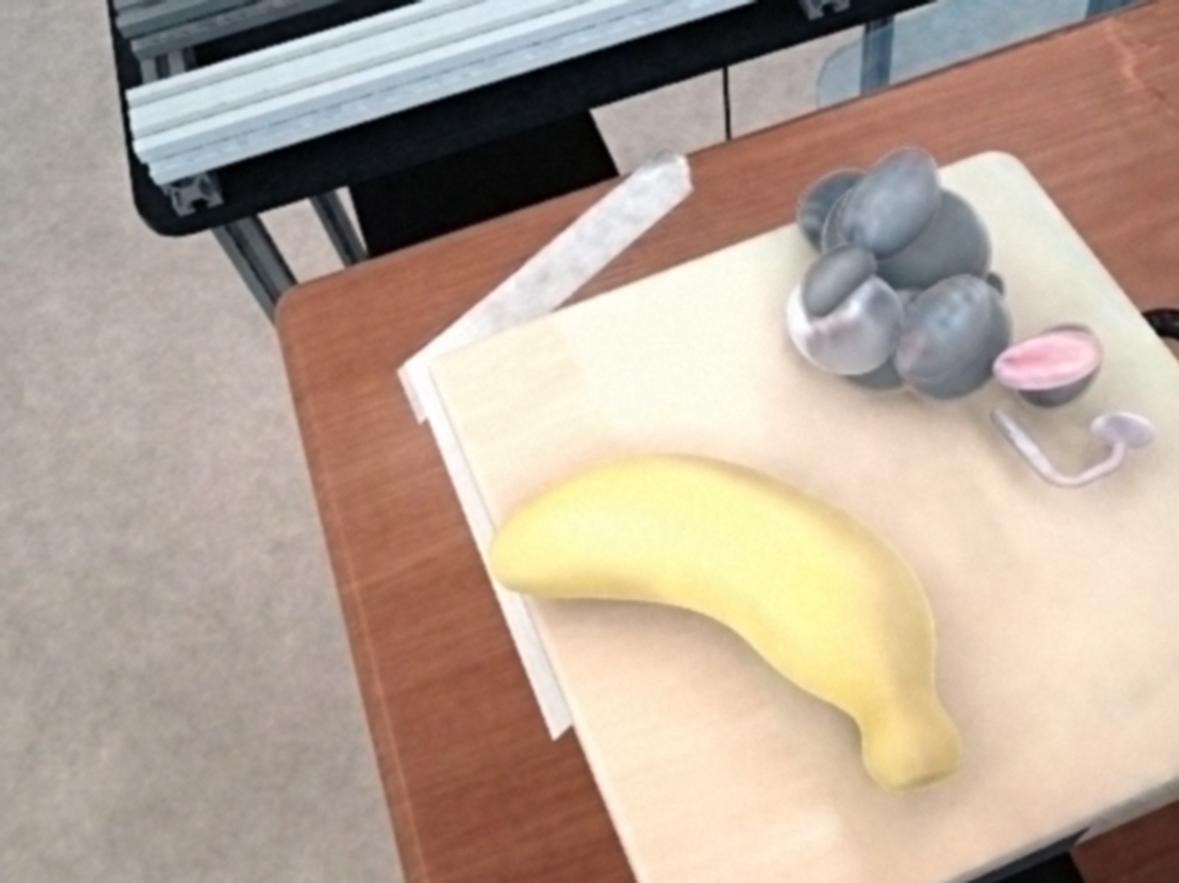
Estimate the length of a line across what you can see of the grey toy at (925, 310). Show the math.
Physical span: about 3.9 cm
Opposite edges: (847, 384), (991, 249)
Apparent span = sqrt((991 - 847)^2 + (384 - 249)^2) = 197 px
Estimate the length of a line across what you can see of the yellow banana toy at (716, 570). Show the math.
Physical span: about 7.9 cm
Opposite edges: (552, 483), (934, 686)
Apparent span = sqrt((934 - 552)^2 + (686 - 483)^2) = 433 px
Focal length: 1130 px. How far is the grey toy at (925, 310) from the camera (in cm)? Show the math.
Distance from the camera = focal length * physical span / apparent span = 1130 * 3.9 / 197 = 22.4 cm
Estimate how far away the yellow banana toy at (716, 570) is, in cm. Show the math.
Distance from the camera = focal length * physical span / apparent span = 1130 * 7.9 / 433 = 20.6 cm
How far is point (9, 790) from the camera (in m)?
1.033
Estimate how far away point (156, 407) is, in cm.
123.0
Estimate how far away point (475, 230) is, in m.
0.417
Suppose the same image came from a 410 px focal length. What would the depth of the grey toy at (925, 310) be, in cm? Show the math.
Distance from the camera = focal length * physical span / apparent span = 410 * 3.9 / 197 = 8.1 cm
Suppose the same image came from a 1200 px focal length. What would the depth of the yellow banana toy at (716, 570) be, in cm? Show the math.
Distance from the camera = focal length * physical span / apparent span = 1200 * 7.9 / 433 = 21.9 cm
